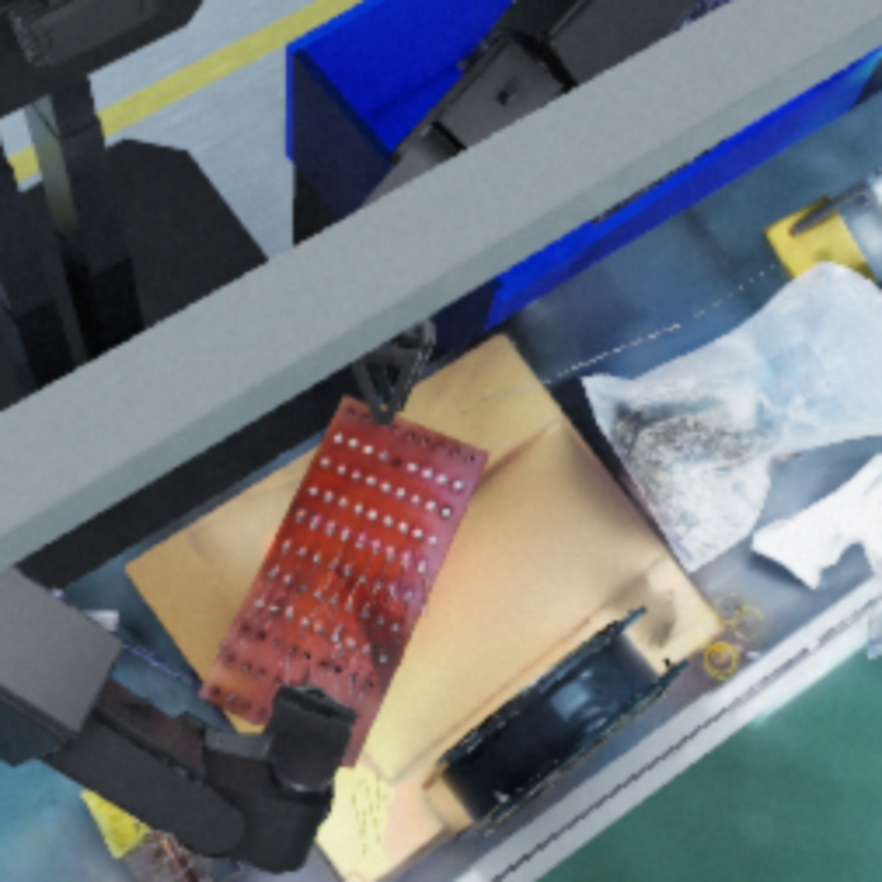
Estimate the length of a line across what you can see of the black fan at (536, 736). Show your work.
Physical span ≈ 19.5 cm
Edges: (456, 801), (641, 653)
Span in pixels = sqrt((641 - 456)^2 + (801 - 653)^2) = 237 px
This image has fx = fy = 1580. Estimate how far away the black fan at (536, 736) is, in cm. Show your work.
Distance from the camera = focal length * physical span / span in pixels = 1580 * 19.5 / 237 = 130.0 cm
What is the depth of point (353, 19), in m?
1.84
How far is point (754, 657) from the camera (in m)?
1.51
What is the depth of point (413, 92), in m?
2.07
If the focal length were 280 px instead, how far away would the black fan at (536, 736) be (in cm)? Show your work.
Distance from the camera = focal length * physical span / span in pixels = 280 * 19.5 / 237 = 23.0 cm
